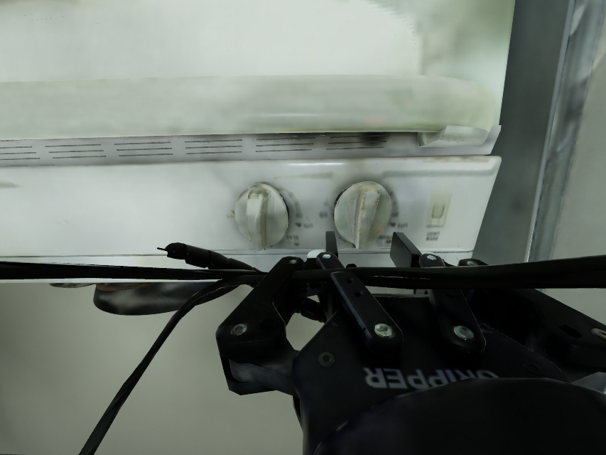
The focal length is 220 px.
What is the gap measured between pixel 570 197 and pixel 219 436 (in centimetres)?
181.1

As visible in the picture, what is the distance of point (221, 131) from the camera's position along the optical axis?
0.145 metres

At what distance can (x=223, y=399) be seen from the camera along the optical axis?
1.236 meters

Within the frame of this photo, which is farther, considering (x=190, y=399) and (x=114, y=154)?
(x=190, y=399)

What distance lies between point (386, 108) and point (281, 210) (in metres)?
0.107

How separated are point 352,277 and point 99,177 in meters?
0.238

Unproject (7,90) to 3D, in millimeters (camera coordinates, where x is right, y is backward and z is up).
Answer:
(-177, -142, 83)

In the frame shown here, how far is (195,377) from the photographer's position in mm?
1225

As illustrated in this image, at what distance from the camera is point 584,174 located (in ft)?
0.471

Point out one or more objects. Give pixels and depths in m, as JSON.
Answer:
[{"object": "burner knob", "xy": [361, 203], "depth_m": 0.167}]

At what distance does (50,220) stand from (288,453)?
5.559ft

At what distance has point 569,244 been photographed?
0.153 m

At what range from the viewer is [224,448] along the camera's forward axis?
4.277 ft

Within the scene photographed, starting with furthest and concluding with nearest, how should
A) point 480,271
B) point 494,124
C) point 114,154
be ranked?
point 114,154
point 494,124
point 480,271

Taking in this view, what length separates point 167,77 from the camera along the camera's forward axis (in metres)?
0.137

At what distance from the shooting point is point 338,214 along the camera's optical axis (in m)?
0.189

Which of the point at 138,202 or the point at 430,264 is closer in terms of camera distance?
the point at 430,264

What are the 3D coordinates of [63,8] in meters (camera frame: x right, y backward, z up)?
(-0.184, -0.179, 0.170)
